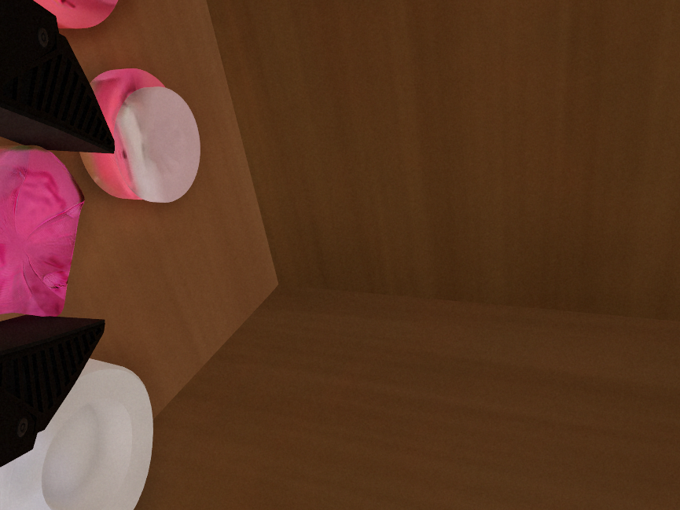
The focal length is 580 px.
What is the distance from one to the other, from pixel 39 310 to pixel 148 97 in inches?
4.45

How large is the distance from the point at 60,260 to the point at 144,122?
3.43 inches

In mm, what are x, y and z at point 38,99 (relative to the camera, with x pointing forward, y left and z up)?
(147, 78, 40)

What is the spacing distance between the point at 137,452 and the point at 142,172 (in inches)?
4.80

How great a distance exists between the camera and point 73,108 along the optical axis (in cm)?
16.3

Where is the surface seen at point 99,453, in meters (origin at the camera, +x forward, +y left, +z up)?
(0.240, 0.102, -0.083)

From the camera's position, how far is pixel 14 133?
16.5 centimetres

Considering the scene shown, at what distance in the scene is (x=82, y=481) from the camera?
0.234 metres

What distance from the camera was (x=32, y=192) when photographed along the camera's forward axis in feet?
0.613

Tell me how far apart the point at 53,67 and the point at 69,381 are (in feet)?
0.295

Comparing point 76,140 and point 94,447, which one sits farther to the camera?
point 94,447

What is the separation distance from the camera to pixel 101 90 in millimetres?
244

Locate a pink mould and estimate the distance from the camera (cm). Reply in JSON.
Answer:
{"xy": [24, 225], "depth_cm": 18.5}

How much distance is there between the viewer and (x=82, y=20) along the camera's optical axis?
0.230 metres

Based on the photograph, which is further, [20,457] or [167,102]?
[167,102]

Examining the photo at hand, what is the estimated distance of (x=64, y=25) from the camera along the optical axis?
0.733ft

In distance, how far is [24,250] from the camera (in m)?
0.182

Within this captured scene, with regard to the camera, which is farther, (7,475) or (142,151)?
(142,151)
